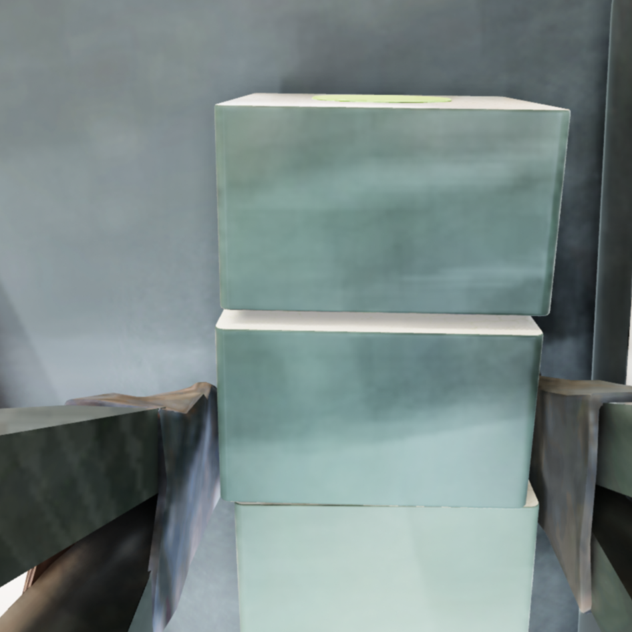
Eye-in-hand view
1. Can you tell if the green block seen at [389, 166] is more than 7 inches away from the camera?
No.
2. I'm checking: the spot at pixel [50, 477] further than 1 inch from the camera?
Yes.
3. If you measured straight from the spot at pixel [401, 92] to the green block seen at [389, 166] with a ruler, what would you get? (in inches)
1.7
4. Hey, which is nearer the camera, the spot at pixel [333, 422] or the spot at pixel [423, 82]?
spot at pixel [333, 422]
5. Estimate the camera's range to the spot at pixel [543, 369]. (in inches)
5.1
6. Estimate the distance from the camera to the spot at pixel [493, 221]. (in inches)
3.1
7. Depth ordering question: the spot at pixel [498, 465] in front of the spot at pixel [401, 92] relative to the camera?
Yes.
